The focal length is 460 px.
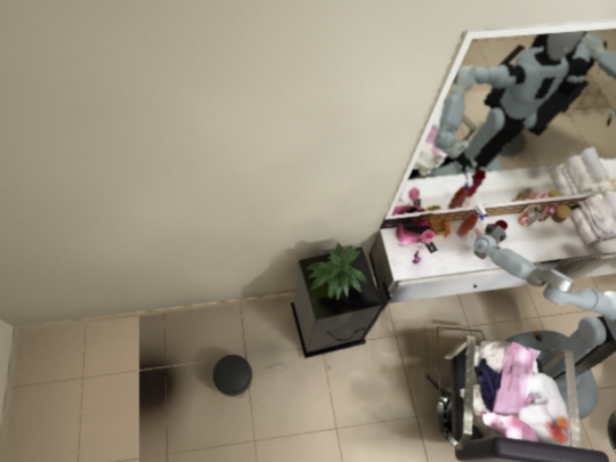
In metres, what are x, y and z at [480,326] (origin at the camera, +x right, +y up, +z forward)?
(1.210, -0.673, 3.293)

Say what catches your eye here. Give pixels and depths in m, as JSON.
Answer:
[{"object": "large white towel", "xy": [536, 414], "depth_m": 2.357}, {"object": "navy towel", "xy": [483, 371], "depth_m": 2.478}, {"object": "reddish-brown spray bottle", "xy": [464, 226], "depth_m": 2.468}, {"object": "long pink towel", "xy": [513, 380], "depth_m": 2.418}, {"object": "pink white cloth", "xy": [499, 424], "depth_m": 2.309}]

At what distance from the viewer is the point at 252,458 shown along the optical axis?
2794 millimetres

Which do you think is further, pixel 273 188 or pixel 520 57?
pixel 273 188

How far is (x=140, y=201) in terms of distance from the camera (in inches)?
76.95

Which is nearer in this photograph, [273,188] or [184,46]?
[184,46]

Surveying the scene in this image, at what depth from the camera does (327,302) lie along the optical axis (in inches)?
96.96

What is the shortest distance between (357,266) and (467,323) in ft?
3.937

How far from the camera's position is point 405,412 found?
2.986 metres

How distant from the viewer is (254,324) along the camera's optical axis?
3182mm

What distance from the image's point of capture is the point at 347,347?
3075 millimetres

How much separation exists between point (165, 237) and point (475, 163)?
1502 mm

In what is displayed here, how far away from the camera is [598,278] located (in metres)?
3.537

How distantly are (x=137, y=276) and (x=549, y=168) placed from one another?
222.9 cm

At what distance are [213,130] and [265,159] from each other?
0.877 ft

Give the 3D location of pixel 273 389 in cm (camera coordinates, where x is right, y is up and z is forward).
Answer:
(-22.7, -102.8, 299.0)

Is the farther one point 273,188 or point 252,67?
point 273,188

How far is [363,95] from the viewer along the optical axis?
1.614m
